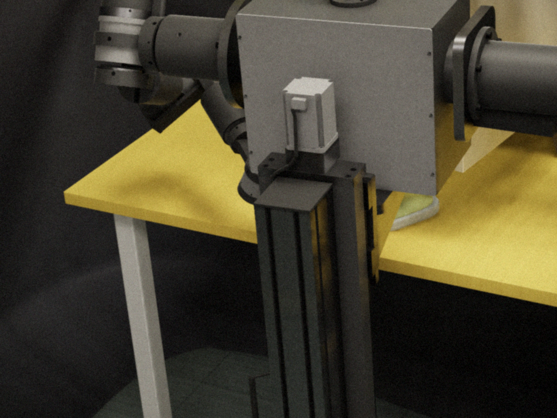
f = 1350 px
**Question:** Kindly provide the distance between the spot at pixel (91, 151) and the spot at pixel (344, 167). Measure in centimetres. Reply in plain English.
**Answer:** Between the spot at pixel (91, 151) and the spot at pixel (344, 167), the distance is 173 centimeters.

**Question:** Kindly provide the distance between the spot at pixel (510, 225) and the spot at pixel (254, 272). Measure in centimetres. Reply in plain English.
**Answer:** Between the spot at pixel (510, 225) and the spot at pixel (254, 272), the distance is 138 centimeters.

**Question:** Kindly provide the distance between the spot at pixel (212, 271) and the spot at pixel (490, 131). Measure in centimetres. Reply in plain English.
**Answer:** Between the spot at pixel (212, 271) and the spot at pixel (490, 131), the distance is 153 centimeters.

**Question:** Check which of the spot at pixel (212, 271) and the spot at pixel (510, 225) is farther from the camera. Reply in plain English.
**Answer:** Given the spot at pixel (212, 271) and the spot at pixel (510, 225), the farther one from the lens is the spot at pixel (212, 271).

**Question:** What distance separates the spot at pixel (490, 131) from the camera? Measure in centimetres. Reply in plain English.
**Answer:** The spot at pixel (490, 131) is at a depth of 222 centimeters.

